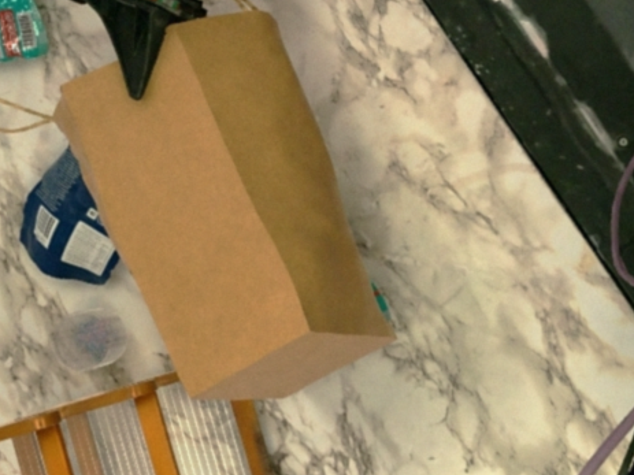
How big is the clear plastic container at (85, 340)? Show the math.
Physical size ≈ 6.1 cm
Opposite edges: (53, 340), (113, 340)
Size in the image = 113 - 53 = 60 px
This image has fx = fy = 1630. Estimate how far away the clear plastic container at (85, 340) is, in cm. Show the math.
Depth = focal length × physical size / size in the image = 1630 × 6.1 / 60 = 165.7 cm
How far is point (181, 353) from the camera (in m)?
1.334
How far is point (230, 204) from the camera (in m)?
1.340
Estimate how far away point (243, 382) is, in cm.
136.8
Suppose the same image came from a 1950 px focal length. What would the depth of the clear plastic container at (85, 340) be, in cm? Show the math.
Depth = focal length × physical size / size in the image = 1950 × 6.1 / 60 = 198.2 cm
